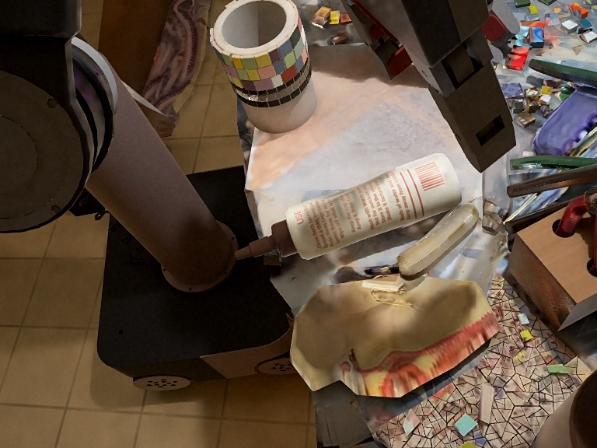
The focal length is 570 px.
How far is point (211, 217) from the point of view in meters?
1.225

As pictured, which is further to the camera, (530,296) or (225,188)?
(225,188)

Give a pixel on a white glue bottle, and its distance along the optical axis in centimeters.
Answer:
(405, 184), 59.4 centimeters

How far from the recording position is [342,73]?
77.0cm

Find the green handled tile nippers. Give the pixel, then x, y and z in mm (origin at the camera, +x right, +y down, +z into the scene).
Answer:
(540, 160), at (263, -69, 615)

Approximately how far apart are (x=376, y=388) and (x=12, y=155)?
1.346 feet

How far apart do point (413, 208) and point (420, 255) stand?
0.056 metres

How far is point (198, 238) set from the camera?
1168 millimetres

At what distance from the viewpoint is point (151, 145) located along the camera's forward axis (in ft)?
3.116

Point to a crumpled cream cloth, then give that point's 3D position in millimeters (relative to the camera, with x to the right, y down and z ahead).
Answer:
(354, 320), at (57, 98, 575)

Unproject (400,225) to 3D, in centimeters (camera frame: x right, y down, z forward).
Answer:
(11.1, 0.2, 61.5)

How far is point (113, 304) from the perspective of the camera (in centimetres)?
133.5

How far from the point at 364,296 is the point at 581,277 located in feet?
0.665

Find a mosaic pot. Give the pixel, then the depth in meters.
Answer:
(261,61), 0.623 meters

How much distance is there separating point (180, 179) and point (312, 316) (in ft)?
1.844

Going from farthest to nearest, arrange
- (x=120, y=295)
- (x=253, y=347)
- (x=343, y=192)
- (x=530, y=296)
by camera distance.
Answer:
(x=120, y=295) > (x=253, y=347) > (x=343, y=192) > (x=530, y=296)

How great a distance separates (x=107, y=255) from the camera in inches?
55.31

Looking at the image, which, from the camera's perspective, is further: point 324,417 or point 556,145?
point 556,145

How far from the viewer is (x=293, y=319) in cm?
61.4

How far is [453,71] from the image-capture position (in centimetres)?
34.2

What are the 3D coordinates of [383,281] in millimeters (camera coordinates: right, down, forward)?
(88, 60, 587)
